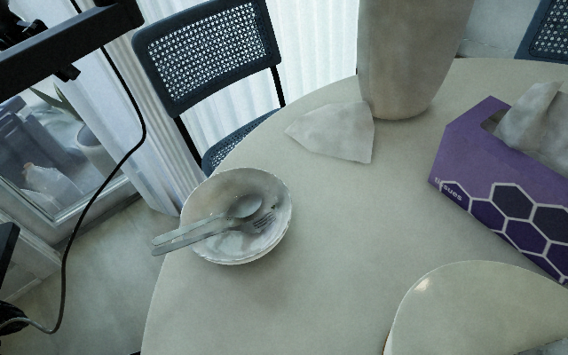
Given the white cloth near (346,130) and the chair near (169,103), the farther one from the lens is the chair.
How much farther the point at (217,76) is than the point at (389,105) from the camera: 42 centimeters.
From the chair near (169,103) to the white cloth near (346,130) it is 60 centimeters.
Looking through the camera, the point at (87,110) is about 111 centimeters away.
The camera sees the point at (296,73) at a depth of 168 centimeters.
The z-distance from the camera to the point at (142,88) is 108 centimeters.
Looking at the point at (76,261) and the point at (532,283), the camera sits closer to the point at (532,283).
